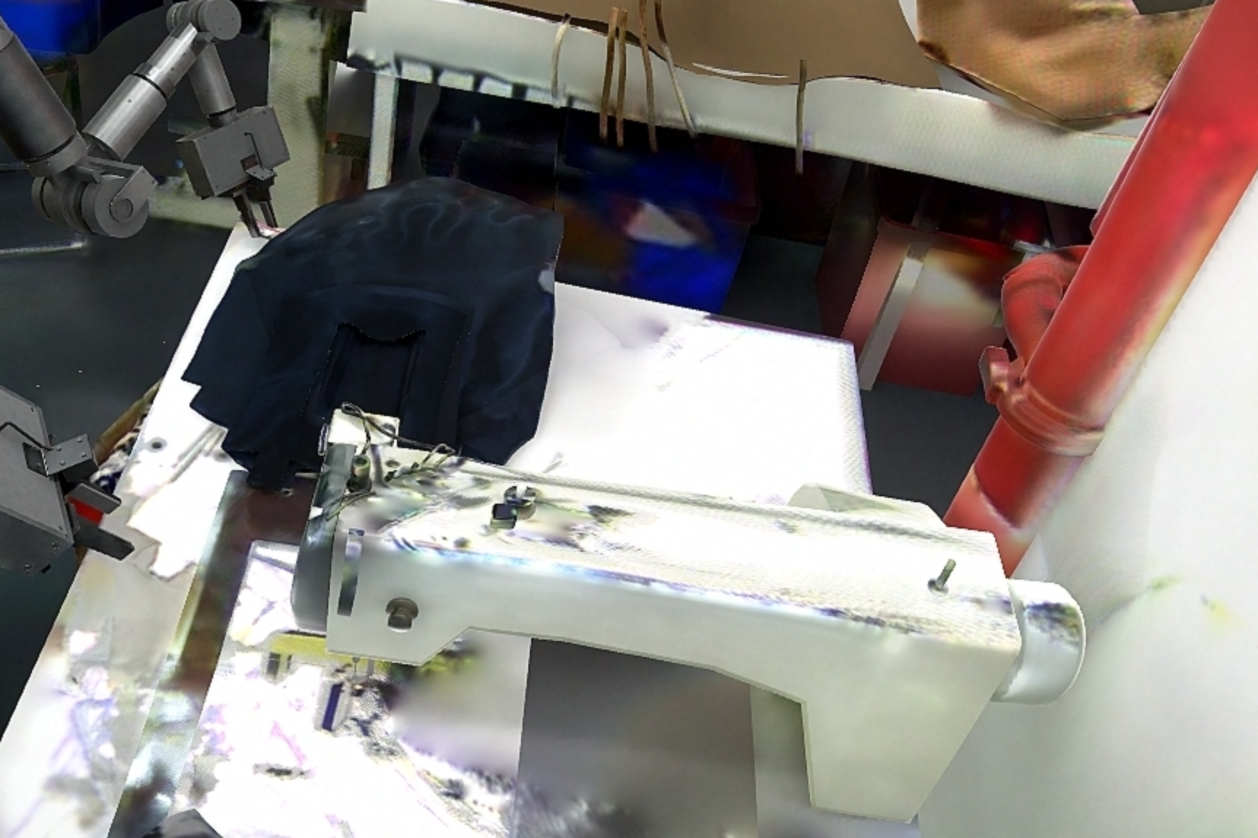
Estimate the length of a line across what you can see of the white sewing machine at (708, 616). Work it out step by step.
Real size ≈ 72.7 cm
Opposite edges: (309, 516), (1051, 702)
Apparent size = √((1051 - 309)² + (702 - 516)²) = 765 px
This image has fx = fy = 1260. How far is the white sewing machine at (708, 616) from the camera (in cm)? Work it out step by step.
Depth = focal length × real size / apparent size = 1260 × 72.7 / 765 = 119.7 cm
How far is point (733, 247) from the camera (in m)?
3.439
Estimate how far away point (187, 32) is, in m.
1.694
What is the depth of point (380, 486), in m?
1.173
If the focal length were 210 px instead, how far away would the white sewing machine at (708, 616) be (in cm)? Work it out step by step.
Depth = focal length × real size / apparent size = 210 × 72.7 / 765 = 20.0 cm
